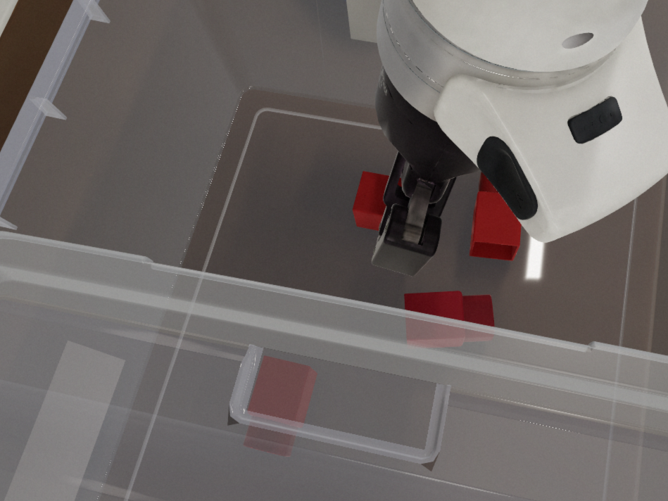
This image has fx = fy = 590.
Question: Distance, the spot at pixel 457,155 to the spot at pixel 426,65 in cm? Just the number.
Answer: 6.5

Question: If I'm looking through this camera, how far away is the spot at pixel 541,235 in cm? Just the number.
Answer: 20.9

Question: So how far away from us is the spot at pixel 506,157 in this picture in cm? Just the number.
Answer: 20.7

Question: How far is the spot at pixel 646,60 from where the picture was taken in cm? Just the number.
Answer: 20.7

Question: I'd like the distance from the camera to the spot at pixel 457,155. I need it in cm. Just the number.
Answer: 26.1

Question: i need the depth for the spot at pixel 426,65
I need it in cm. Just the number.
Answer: 20.5

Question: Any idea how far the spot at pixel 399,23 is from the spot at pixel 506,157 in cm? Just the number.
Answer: 6.0

